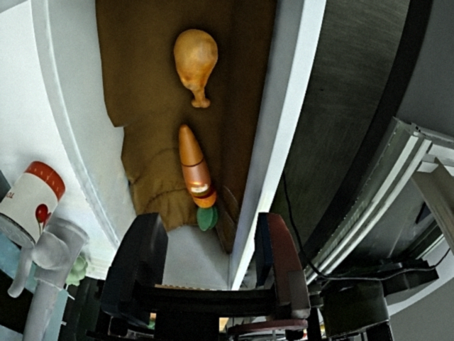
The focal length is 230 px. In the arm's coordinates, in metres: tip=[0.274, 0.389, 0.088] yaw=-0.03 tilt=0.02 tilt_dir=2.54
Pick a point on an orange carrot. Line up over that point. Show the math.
Orange carrot: pixel (201, 185)
Spot straight below the gripper: (222, 92)
Offset right in the picture ~ -0.027 m
Offset up in the picture ~ -0.112 m
Picture right, in the arm's axes = (cos(yaw), sin(yaw)) = (cos(-0.03), sin(-0.03)) = (1.000, -0.030)
Picture up, in the arm's axes = (-sin(yaw), cos(yaw)) = (0.030, 1.000)
Move = offset right * picture right + offset up * picture up = -0.027 * (1.000, -0.030) + (-0.112) * (0.030, 1.000) = (-0.030, -0.111) m
Goal = tip + move = (0.274, 0.389) + (-0.030, -0.111) = (0.244, 0.278) m
Distance to move = sqrt((-0.030)**2 + (-0.111)**2) = 0.115 m
Lined up already (within 0.02 m)? 0.115 >= 0.02, so no
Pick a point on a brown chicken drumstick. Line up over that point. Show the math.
Brown chicken drumstick: pixel (188, 54)
Spot straight below the gripper: (222, 92)
Offset right in the picture ~ -0.030 m
Offset up in the picture ~ 0.053 m
Picture right, in the arm's axes = (cos(yaw), sin(yaw)) = (cos(-0.03), sin(-0.03)) = (1.000, -0.030)
Picture up, in the arm's axes = (-sin(yaw), cos(yaw)) = (0.030, 1.000)
Move = offset right * picture right + offset up * picture up = -0.030 * (1.000, -0.030) + 0.053 * (0.030, 1.000) = (-0.028, 0.054) m
Goal = tip + move = (0.274, 0.389) + (-0.028, 0.054) = (0.246, 0.443) m
Distance to move = sqrt((-0.028)**2 + 0.054**2) = 0.061 m
Lined up already (within 0.02 m)? 0.061 >= 0.02, so no
